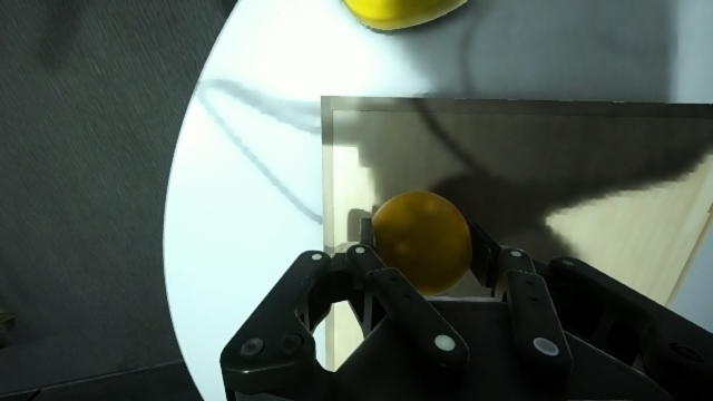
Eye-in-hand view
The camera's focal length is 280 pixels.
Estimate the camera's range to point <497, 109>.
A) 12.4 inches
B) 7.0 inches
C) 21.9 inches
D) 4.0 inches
B) 7.0 inches
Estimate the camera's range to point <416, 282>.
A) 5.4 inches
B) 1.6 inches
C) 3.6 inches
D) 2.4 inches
A) 5.4 inches
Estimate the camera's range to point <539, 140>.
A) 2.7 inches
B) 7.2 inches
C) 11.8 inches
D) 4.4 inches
B) 7.2 inches
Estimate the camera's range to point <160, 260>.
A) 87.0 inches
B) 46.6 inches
B) 46.6 inches
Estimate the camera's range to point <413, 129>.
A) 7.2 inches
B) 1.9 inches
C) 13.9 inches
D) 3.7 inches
A) 7.2 inches
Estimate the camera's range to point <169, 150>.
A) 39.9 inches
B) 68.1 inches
A) 39.9 inches
